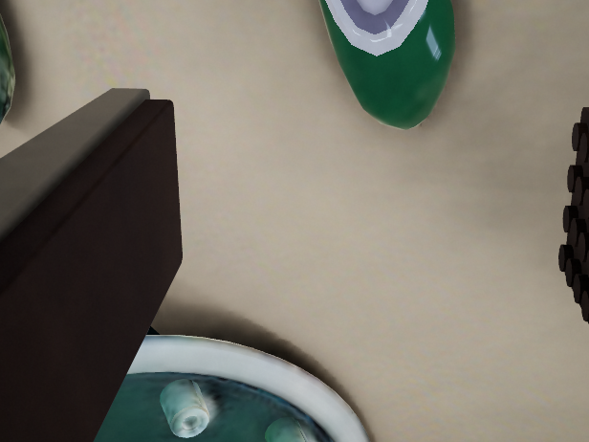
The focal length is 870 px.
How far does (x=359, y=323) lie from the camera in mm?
203

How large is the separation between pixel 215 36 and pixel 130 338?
94mm

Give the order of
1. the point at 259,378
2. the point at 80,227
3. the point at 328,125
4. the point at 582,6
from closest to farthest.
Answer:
the point at 80,227, the point at 582,6, the point at 328,125, the point at 259,378

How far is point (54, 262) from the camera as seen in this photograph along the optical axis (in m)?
0.062

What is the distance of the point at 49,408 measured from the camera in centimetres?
6.2

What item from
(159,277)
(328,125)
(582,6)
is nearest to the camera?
(159,277)

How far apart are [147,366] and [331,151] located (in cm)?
6.0

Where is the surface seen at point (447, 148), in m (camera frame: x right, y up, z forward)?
(0.030, 0.014, 0.173)

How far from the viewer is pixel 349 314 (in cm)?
20.2

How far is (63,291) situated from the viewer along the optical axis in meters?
0.064

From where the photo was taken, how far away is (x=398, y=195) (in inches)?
7.12

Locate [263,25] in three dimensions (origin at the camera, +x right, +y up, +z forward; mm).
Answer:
(-6, 36, 162)

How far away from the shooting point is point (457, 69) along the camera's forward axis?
0.162 m

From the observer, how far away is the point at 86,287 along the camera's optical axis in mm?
69

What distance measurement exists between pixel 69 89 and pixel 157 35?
2.3cm

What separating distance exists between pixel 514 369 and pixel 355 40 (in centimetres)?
9.7

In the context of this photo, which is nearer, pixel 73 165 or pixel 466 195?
pixel 73 165

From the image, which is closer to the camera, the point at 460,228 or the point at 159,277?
the point at 159,277

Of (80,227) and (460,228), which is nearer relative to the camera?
(80,227)

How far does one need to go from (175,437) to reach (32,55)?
0.091 m

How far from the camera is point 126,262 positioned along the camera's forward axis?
0.081 meters

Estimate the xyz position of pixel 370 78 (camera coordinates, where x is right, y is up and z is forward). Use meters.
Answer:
(0.013, 0.025, 0.153)
